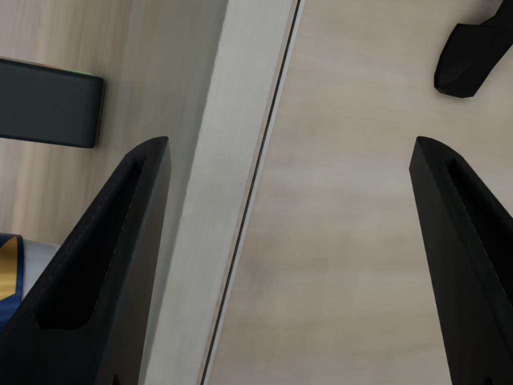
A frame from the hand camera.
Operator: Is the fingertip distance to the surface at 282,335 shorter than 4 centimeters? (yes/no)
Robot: no
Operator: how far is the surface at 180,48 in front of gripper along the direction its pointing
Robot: 6.3 centimeters
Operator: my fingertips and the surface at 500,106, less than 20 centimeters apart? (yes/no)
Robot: yes
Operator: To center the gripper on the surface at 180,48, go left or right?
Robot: left
